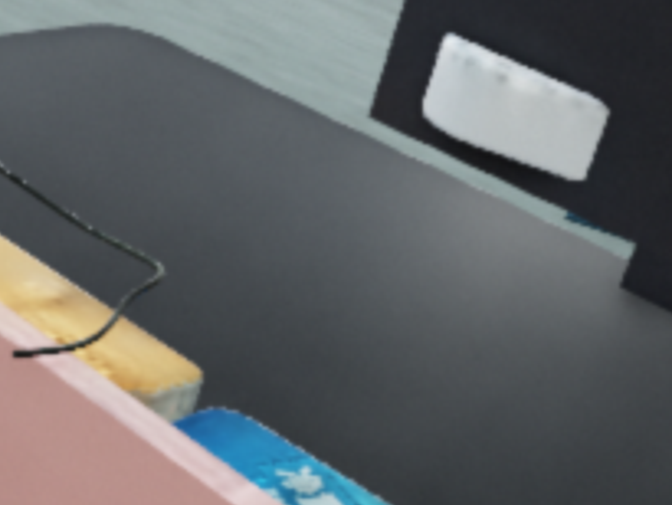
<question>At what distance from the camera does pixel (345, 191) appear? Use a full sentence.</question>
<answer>Relative to the camera, pixel (345, 191) sits at a depth of 1.147 metres.</answer>
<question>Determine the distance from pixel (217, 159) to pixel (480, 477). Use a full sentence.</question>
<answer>Pixel (217, 159) and pixel (480, 477) are 0.400 metres apart.</answer>
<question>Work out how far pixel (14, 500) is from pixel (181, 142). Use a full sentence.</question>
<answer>Pixel (181, 142) lies at a distance from pixel (14, 500) of about 0.662 metres.</answer>
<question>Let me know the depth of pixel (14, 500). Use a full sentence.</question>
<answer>Pixel (14, 500) appears at a camera distance of 0.499 metres.</answer>
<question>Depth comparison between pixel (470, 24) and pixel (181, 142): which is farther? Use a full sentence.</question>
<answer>In terms of distance to the camera, between pixel (470, 24) and pixel (181, 142) the larger belongs to pixel (181, 142).</answer>
